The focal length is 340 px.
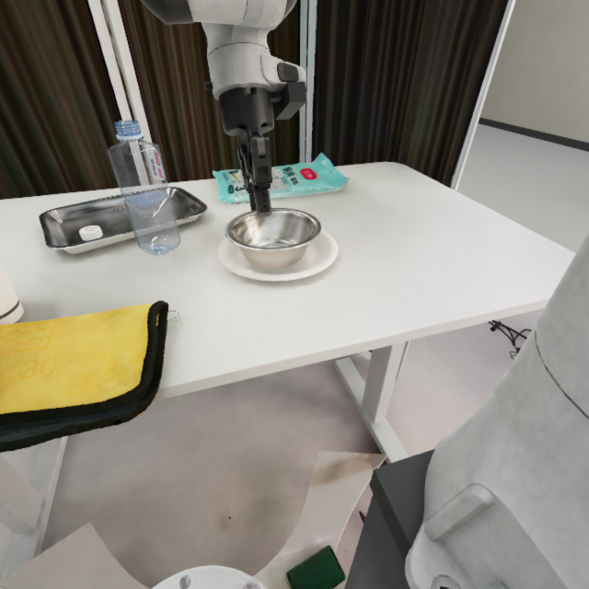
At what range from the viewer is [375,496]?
239mm

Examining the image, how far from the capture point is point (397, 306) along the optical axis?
0.411 m

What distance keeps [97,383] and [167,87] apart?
757mm

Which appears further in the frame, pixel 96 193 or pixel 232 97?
pixel 96 193

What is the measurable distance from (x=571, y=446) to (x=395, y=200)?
0.624m

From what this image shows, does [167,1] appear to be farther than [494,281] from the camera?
No

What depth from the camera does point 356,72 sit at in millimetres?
864

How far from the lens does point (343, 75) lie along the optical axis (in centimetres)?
89.4

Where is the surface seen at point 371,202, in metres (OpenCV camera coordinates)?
(0.155, -0.187, 0.679)

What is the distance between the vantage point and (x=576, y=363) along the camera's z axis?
0.118 meters

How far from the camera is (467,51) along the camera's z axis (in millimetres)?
694

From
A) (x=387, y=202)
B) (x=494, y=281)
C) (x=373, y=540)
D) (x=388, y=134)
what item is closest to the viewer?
(x=373, y=540)

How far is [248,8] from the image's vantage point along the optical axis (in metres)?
0.373

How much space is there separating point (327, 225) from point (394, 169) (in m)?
0.373

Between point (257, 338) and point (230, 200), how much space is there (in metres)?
0.387

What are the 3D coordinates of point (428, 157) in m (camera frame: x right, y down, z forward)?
(0.333, -0.340, 0.836)

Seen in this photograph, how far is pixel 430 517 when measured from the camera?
0.649 ft
